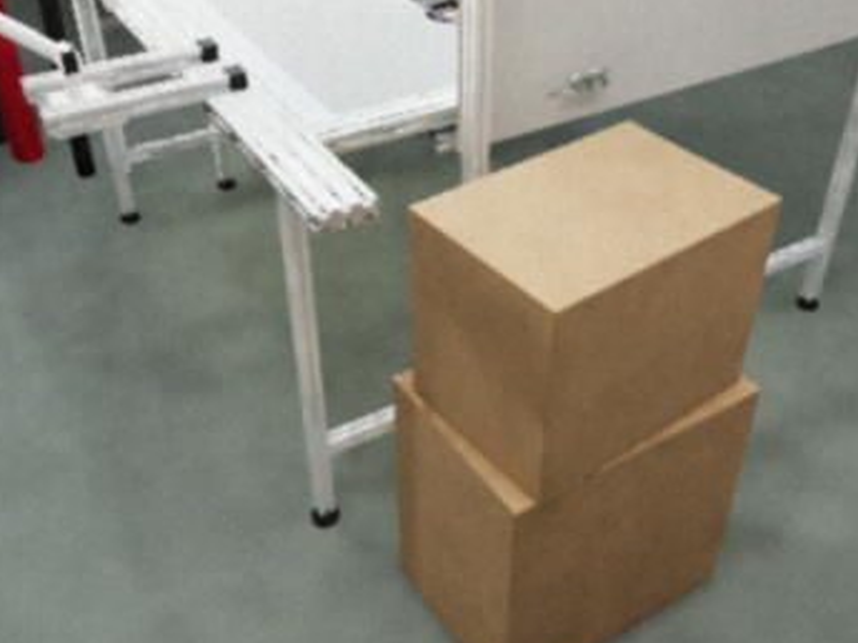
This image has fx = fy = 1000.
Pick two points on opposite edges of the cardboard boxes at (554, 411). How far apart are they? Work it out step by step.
Real span ≈ 54.2 cm
Opposite edges: (392, 397), (750, 429)
Apparent span = √((750 - 392)² + (429 - 397)²) = 359 px
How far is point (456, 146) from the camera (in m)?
1.531
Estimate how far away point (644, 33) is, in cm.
160.5
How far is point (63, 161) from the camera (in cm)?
291.4
